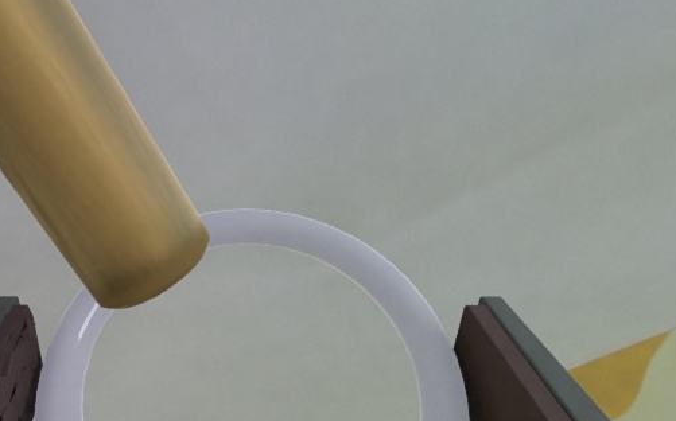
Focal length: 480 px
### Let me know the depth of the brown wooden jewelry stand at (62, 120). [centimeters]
approximately 4.6 cm

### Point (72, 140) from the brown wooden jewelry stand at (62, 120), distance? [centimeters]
approximately 0.2 cm

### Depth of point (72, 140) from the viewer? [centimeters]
approximately 4.6 cm

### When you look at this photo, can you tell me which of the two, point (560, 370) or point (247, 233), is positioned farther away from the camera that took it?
point (247, 233)

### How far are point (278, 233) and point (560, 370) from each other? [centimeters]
approximately 5.3 cm

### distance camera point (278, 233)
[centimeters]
approximately 10.1 cm

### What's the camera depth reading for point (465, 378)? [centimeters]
approximately 8.7 cm

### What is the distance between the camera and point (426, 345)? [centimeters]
approximately 8.9 cm

